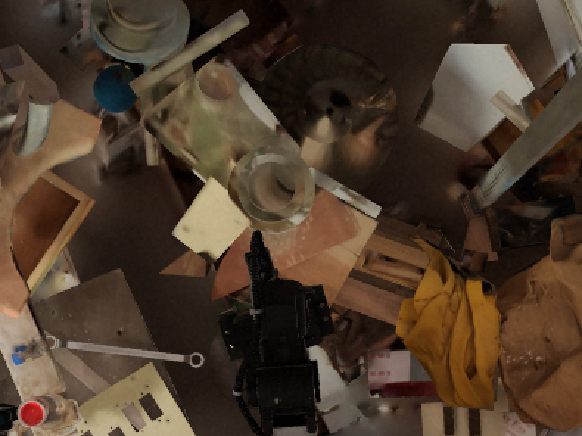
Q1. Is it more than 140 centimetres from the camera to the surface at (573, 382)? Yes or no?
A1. Yes.

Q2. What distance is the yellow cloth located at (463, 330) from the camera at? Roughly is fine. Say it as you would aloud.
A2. Two hundred fifty-seven centimetres.

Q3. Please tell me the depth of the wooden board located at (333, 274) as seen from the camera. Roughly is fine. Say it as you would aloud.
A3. Two hundred fifty-four centimetres.

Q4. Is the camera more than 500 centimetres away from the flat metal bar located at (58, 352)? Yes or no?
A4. No.

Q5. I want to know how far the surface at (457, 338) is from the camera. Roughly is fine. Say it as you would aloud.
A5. Two hundred fifty-nine centimetres.

